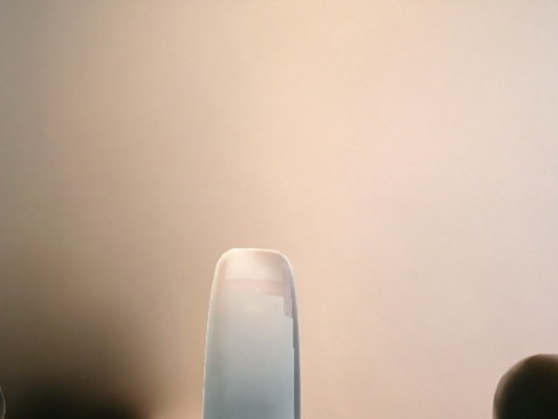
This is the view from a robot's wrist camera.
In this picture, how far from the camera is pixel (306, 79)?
1076 mm or so.
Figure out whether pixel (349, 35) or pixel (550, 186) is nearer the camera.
Pixel (550, 186) is closer.
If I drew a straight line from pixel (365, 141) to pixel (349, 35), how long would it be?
Roughly 263 mm in a straight line.
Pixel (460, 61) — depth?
Maybe 1021 mm.
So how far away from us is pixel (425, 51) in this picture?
Estimated at 1039 mm.
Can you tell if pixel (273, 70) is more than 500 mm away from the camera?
yes
